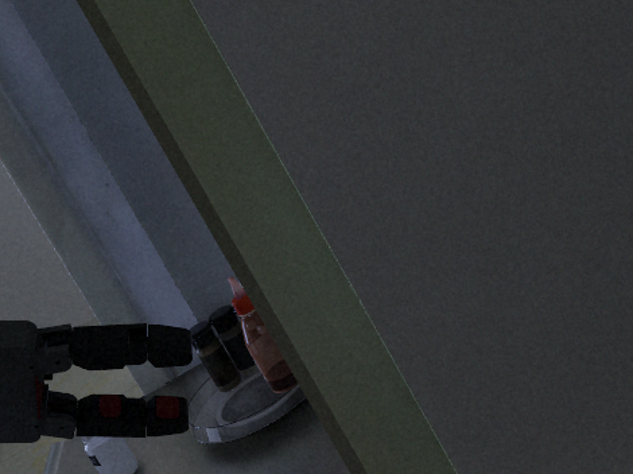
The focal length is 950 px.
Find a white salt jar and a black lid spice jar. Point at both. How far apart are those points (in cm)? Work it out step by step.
White salt jar: at (111, 458), depth ≈ 132.6 cm
Black lid spice jar: at (217, 370), depth ≈ 137.4 cm
Gap in the image plane ≈ 18.5 cm
Depth gap = 137.4 − 132.6 = 4.8 cm
Distance = √(gap in the image plane² + depth gap²) = √(18.5² + 4.8²) = 19.1 cm
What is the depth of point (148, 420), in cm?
120.5
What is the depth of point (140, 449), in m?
1.406
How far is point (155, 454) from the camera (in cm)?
136.1
